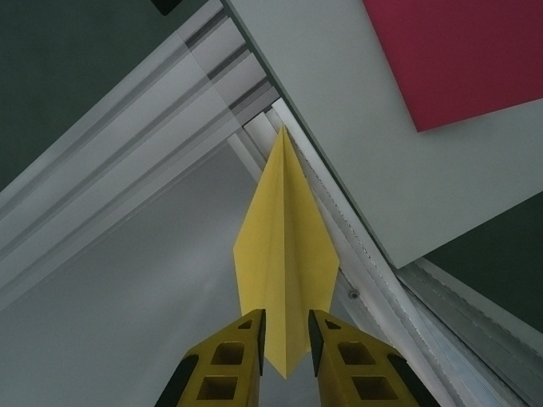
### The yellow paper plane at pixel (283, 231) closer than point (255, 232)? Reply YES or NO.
YES.

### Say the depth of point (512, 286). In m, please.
0.922 meters.

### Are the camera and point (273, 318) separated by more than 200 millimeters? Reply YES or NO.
NO.

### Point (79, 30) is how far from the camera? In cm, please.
89.3 centimeters.

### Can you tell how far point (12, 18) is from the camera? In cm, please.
90.8 centimeters.

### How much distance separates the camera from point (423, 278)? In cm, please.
16.9 centimeters.

